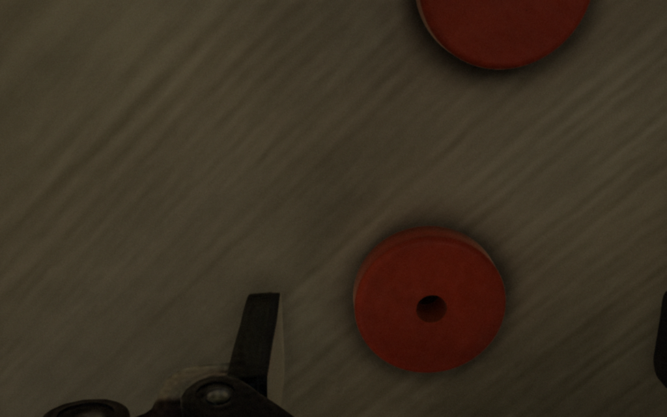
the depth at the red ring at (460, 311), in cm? 17.0 centimeters.
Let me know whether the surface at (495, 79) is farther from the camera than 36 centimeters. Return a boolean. False
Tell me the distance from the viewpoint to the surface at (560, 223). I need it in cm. 17.3 centimeters.
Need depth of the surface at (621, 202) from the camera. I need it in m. 0.172 meters.
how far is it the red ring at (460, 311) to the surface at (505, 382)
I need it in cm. 3.3 centimeters.
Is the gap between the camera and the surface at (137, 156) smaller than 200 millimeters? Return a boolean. True
